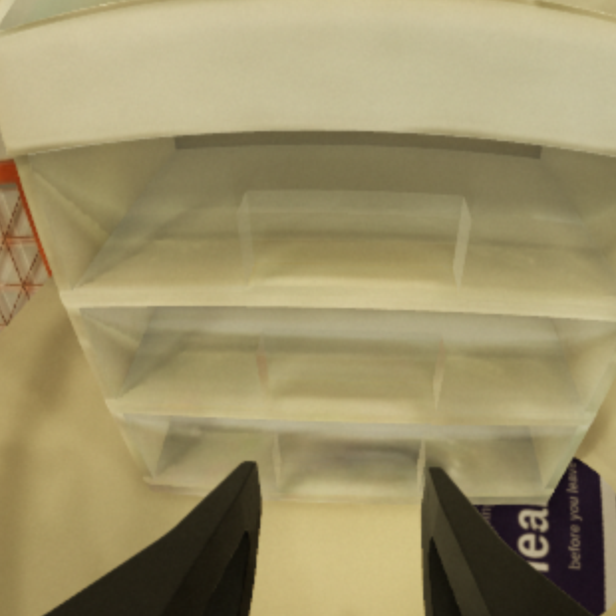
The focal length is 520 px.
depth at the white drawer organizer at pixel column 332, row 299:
181mm
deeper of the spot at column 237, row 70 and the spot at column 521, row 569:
The spot at column 237, row 70
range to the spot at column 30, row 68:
133mm
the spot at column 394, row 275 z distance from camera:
189mm
